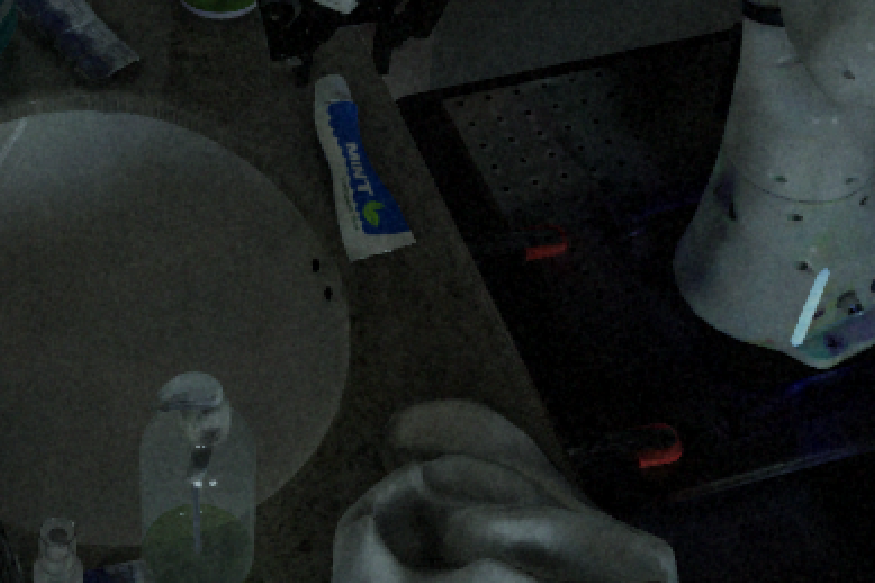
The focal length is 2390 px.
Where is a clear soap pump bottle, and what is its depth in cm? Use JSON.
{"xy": [221, 498], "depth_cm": 145.5}
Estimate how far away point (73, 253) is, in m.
1.886
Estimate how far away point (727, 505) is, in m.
1.731
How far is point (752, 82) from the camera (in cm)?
166.4
